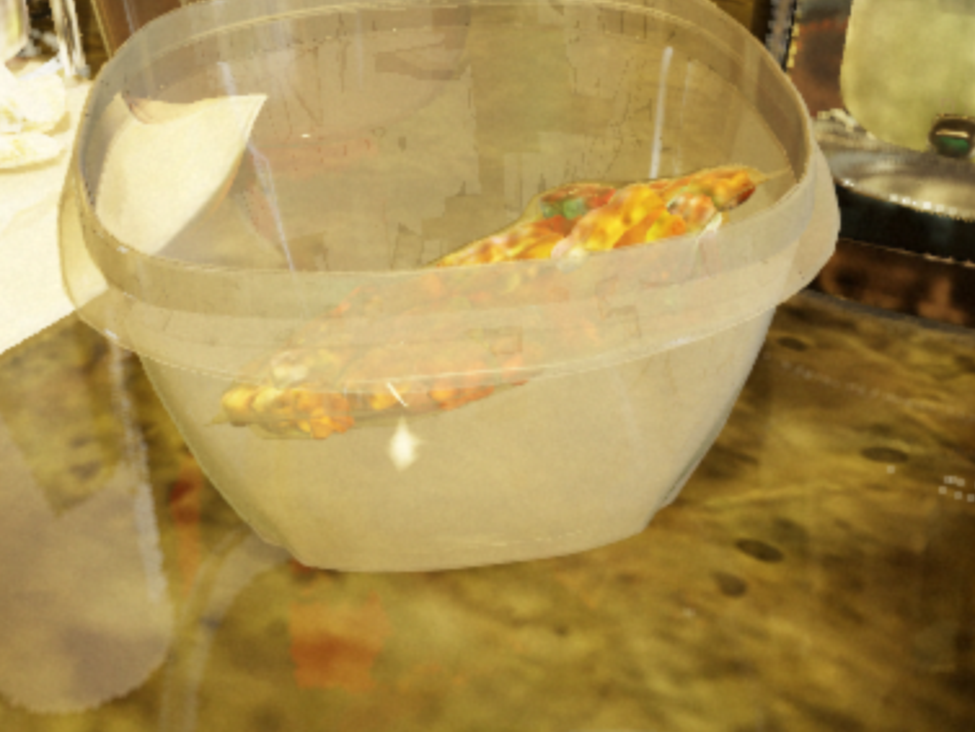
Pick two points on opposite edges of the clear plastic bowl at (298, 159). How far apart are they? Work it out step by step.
True size ≈ 14.4 cm
Edge pixels: (67, 298), (837, 239)
Size in the image = √((837 - 67)² + (298 - 239)²) = 772 px
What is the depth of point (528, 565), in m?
0.33
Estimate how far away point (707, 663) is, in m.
0.31
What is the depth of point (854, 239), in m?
0.40
